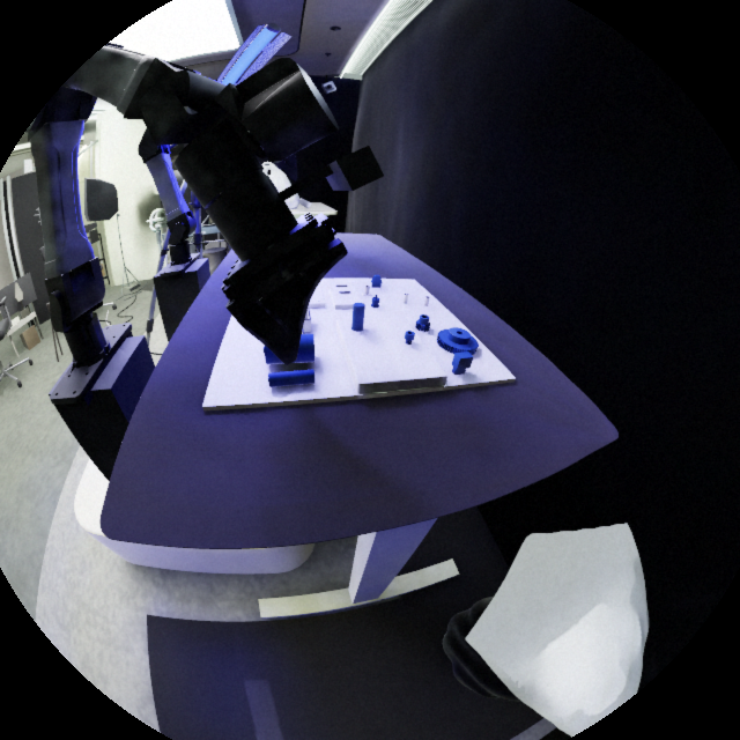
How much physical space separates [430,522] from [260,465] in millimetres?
222

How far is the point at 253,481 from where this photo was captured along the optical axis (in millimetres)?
210

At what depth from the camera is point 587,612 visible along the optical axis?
9.07 inches

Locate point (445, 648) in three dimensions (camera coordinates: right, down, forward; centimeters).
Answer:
(20.5, 75.1, 50.3)

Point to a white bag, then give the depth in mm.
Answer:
(545, 611), 251 mm

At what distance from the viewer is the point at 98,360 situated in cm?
28.4

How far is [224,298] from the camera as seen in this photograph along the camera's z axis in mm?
496

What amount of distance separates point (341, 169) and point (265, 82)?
8.9 cm

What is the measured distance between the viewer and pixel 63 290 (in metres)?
0.196

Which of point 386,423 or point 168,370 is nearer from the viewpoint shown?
point 386,423

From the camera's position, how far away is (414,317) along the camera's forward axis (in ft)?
1.558

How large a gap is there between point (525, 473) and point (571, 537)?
0.291m

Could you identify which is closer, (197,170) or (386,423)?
(197,170)

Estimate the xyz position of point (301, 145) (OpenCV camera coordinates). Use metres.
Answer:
(-0.047, -0.154, 0.153)

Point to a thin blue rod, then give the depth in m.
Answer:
(283, 378), 0.292 m

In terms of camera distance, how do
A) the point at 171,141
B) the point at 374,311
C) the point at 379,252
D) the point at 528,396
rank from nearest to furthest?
1. the point at 171,141
2. the point at 528,396
3. the point at 374,311
4. the point at 379,252

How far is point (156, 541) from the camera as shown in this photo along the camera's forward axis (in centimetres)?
14.8

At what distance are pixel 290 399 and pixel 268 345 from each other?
0.229 ft

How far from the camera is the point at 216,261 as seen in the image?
1.635 metres
